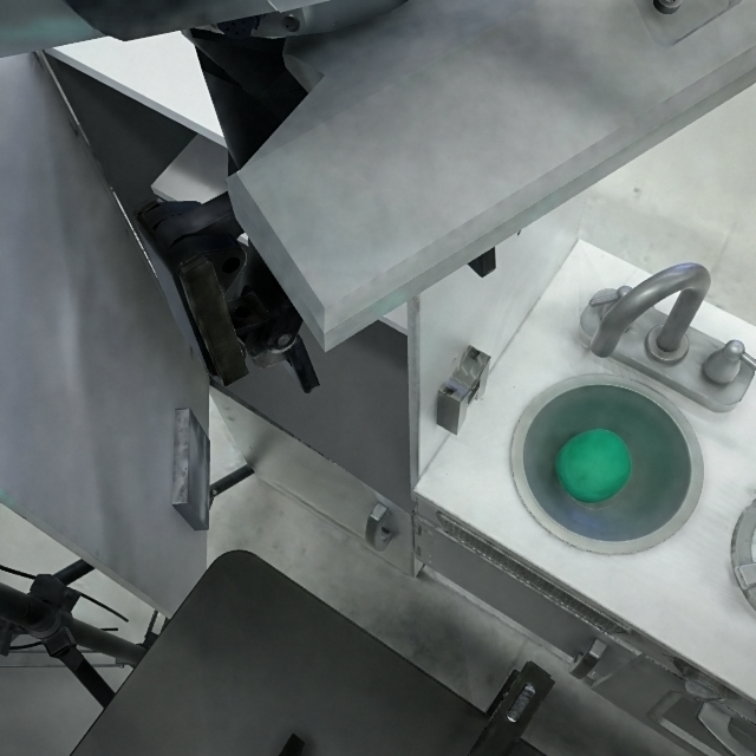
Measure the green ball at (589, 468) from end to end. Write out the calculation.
True size: about 6.7 cm
Edge pixels: (560, 483), (628, 449)
Size in the image = sqrt((628 - 560)^2 + (483 - 449)^2) = 76 px
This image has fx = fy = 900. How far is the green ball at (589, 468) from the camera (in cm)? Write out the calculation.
Depth = focal length * true size / size in the image = 900 * 6.7 / 76 = 79.3 cm
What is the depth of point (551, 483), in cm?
82.9
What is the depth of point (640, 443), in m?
0.83
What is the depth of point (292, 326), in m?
0.31
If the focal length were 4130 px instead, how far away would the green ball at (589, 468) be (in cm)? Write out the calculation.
Depth = focal length * true size / size in the image = 4130 * 6.7 / 76 = 364.1 cm
